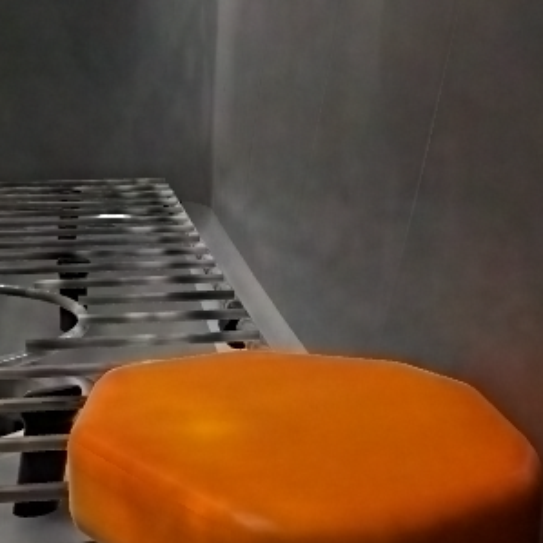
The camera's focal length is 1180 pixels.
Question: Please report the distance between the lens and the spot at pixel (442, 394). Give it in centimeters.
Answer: 19.3 cm

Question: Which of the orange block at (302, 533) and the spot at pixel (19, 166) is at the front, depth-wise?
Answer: the orange block at (302, 533)

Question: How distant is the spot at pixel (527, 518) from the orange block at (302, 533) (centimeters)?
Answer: 3.3 cm

